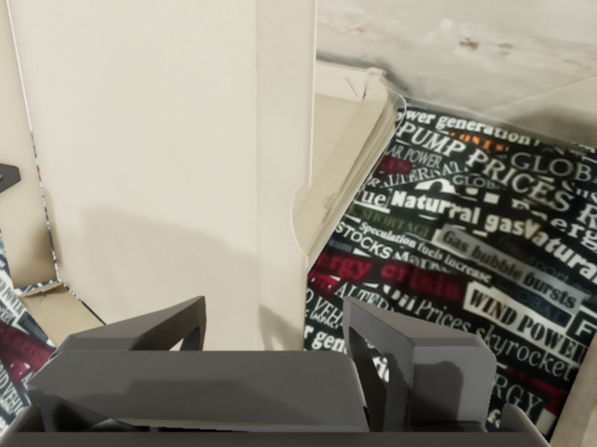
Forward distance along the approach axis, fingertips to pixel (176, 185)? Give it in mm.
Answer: 73
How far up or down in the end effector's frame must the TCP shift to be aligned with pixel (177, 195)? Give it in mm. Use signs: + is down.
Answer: -31
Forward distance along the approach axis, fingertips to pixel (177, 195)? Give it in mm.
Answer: 72
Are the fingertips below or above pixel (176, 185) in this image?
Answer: below
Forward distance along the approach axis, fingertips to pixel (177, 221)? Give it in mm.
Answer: 74
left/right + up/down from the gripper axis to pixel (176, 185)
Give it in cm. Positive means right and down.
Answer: [-5.6, -3.7]
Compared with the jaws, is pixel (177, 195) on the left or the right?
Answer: left
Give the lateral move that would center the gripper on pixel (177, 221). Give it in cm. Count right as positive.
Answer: -5.7
